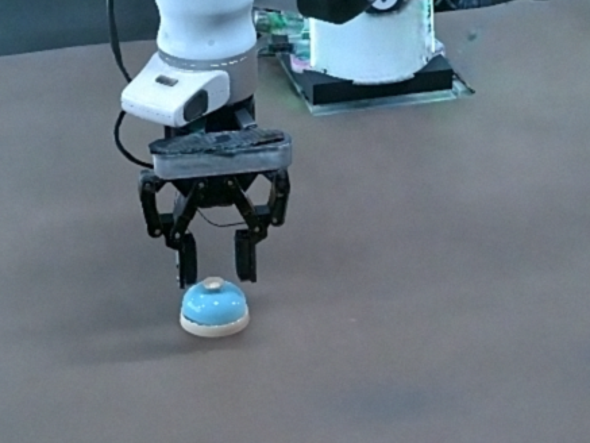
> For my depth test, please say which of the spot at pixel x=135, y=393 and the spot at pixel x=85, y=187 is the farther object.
the spot at pixel x=85, y=187
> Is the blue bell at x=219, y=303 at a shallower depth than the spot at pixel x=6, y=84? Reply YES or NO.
YES
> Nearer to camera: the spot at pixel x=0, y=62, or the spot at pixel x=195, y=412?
the spot at pixel x=195, y=412
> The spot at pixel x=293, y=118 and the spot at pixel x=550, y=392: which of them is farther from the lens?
the spot at pixel x=293, y=118
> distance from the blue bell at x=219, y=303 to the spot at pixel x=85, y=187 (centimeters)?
34 centimetres
